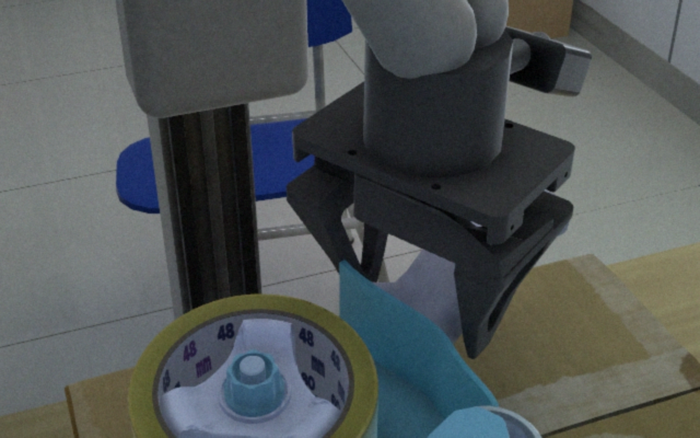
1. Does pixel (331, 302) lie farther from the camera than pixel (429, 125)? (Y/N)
Y
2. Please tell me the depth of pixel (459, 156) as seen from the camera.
Close to 0.390 meters.
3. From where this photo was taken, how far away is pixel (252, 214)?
Looks like 1.185 meters.
